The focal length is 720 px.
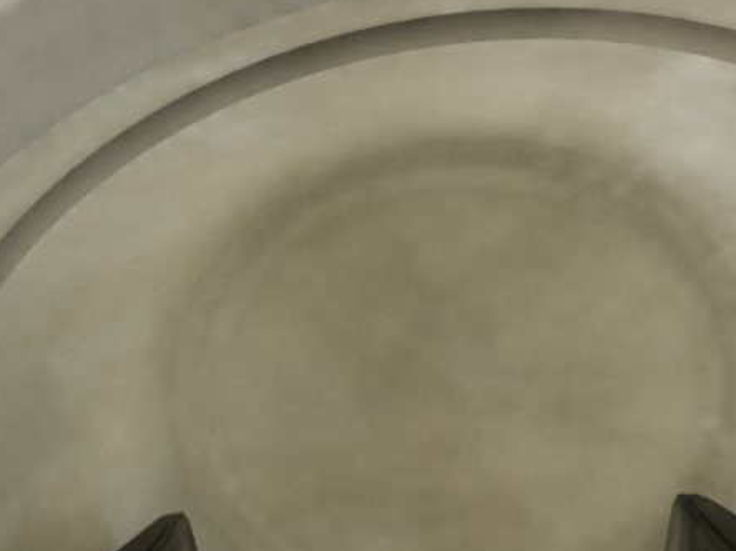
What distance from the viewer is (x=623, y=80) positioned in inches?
2.67

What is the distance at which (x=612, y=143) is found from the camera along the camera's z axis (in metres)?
0.094

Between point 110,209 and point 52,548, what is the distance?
56 millimetres

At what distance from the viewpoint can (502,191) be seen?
0.106m

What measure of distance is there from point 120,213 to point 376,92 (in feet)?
0.093

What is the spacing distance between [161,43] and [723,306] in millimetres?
94

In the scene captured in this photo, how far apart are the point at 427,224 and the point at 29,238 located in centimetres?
5.9

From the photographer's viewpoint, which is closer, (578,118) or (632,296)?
(578,118)

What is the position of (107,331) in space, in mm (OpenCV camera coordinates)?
(-35, 7, 94)

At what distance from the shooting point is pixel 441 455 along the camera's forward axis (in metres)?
0.123

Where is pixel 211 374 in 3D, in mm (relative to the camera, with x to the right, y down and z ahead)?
(-26, 16, 118)

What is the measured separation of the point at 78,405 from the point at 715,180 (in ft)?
0.289

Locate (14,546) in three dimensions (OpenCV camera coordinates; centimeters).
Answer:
(-4.6, 3.5, 9.2)

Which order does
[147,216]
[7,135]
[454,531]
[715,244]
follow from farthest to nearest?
[454,531] > [715,244] > [147,216] > [7,135]

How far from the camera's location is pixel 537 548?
0.429 ft

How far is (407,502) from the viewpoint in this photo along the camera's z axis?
12.7 cm

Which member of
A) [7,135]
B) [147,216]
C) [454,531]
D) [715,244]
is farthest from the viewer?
[454,531]

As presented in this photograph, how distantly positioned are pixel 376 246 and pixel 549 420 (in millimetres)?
42

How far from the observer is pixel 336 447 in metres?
0.123

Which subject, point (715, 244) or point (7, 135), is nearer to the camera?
point (7, 135)

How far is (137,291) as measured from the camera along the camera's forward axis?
0.311 feet

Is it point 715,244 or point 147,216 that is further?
point 715,244

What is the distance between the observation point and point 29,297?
0.072 metres
